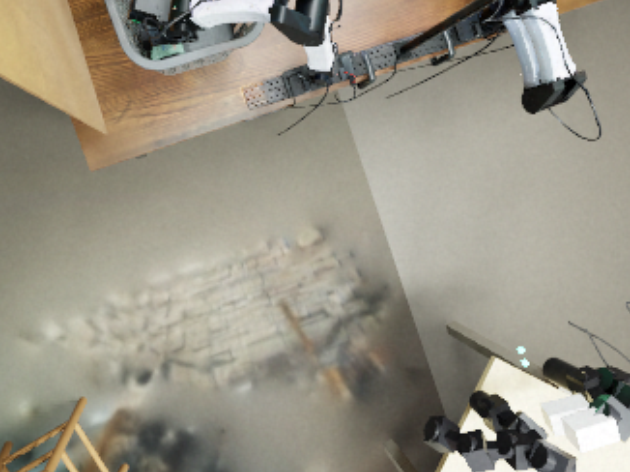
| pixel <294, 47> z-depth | 1.24 m |
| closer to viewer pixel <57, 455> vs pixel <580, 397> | pixel <580, 397> |
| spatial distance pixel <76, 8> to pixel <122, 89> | 0.23 m |
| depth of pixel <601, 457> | 1.61 m |
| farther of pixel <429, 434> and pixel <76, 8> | pixel <429, 434> |
